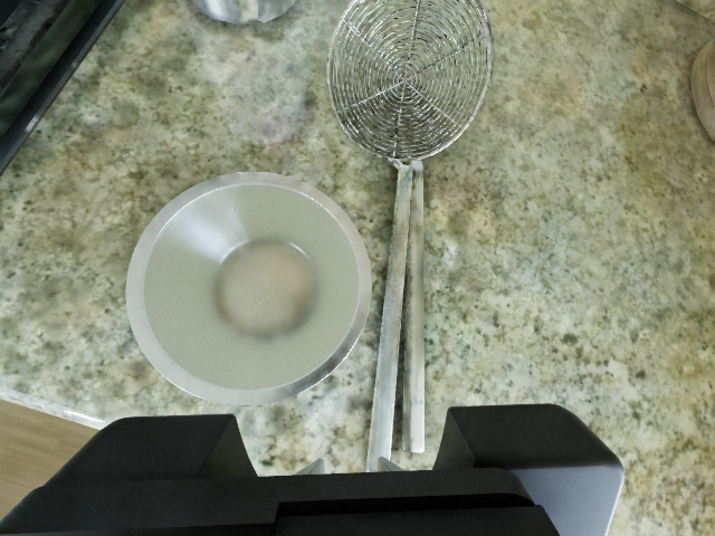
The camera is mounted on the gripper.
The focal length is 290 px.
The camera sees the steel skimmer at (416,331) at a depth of 0.23 m.
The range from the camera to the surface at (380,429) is 0.21 m.
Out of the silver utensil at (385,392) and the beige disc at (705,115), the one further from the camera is the beige disc.
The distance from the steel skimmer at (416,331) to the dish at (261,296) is 0.12 m.
